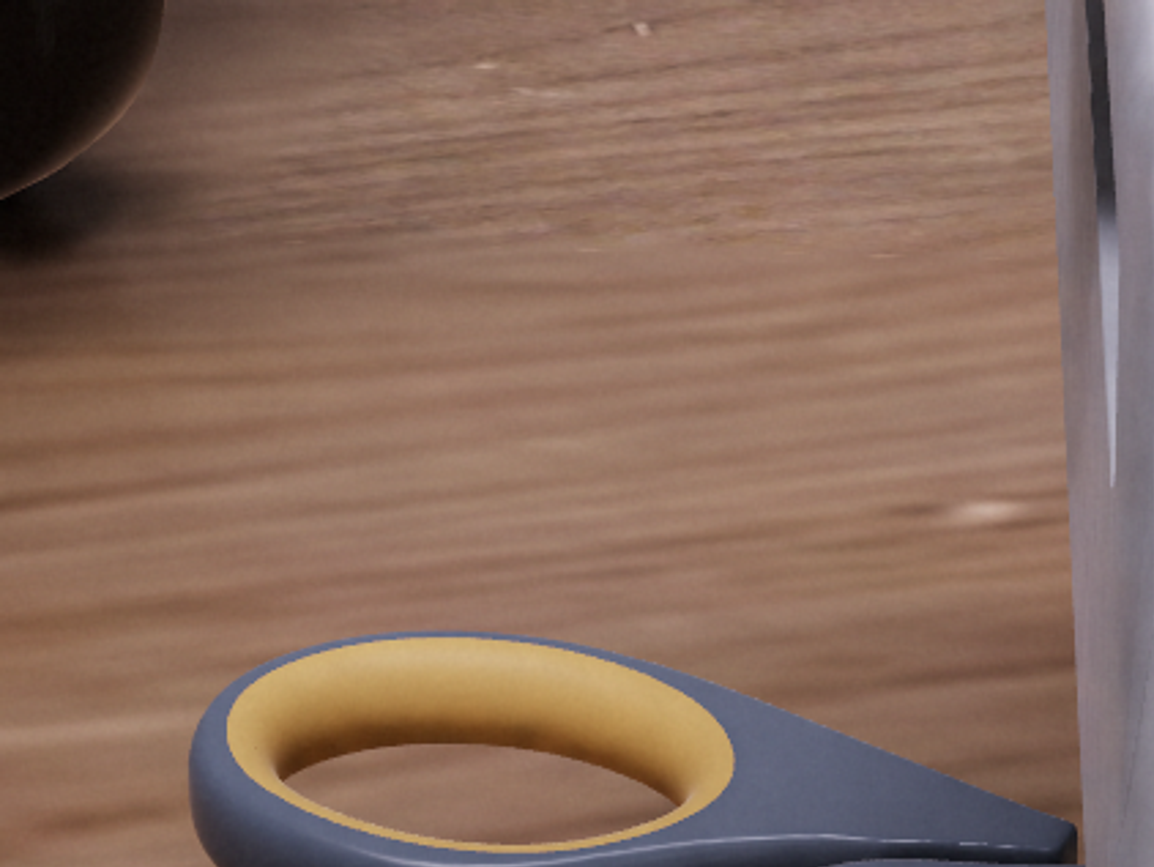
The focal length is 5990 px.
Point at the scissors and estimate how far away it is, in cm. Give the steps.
Position in the image: (780, 805)
Edges: (211, 861), (1076, 861)
Apparent span = 1076 - 211 = 865 px
Physical span: about 7.4 cm
Depth = focal length * physical span / apparent span = 5990 * 7.4 / 865 = 51.2 cm
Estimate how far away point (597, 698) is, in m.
0.530
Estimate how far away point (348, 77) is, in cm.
72.4
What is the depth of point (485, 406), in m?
0.650
